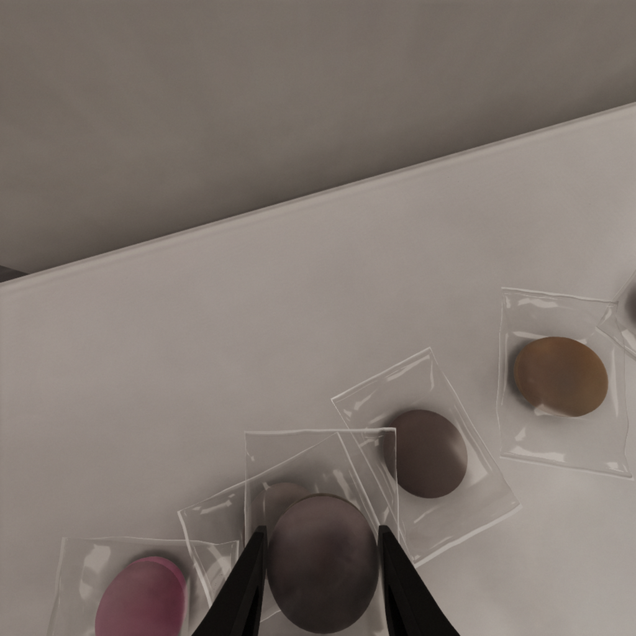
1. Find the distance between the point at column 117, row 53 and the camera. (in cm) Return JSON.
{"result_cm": 8}
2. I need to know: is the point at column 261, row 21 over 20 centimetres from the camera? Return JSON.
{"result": false}
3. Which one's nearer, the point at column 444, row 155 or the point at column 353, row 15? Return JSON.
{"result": "point at column 353, row 15"}
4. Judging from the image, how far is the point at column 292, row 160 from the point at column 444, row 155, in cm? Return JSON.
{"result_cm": 11}
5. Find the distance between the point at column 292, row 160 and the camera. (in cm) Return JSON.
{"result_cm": 14}
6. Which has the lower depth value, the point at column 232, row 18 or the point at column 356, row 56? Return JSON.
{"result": "point at column 232, row 18"}
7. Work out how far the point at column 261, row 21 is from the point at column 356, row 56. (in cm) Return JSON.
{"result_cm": 4}
